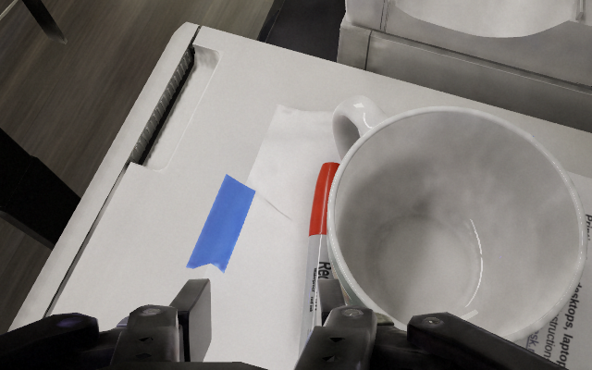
Prompt: How far away does the point at (395, 102) sit from the point where this was shot in m? Reply in plain English.
Response: Looking through the camera, the point at (395, 102) is about 0.389 m away.

Prompt: Is the point at (181, 300) more than 0.3 m from where the picture was taken?
Response: nope

Prompt: camera to the point at (499, 284) distance pls
(Unit: m) Reply in plain English.
Response: The z-distance from the camera to the point at (499, 284) is 0.318 m.

Prompt: Could you estimate how far the point at (545, 48) is from the camera in m? Reply in plain English.
Response: The point at (545, 48) has a depth from the camera of 0.350 m.

Prompt: What's the camera's distance to the point at (578, 343) in m? Reply in plain English.
Response: The scene depth at the point at (578, 343) is 0.320 m.

Prompt: closer to camera: the point at (74, 127) or the point at (165, 139)? Reply in plain English.
Response: When the point at (74, 127) and the point at (165, 139) are compared by distance to the camera, the closer is the point at (165, 139).

Prompt: So how far is the point at (395, 102) from the point at (578, 343) in m? Reply in plain English.
Response: The point at (395, 102) and the point at (578, 343) are 0.189 m apart.

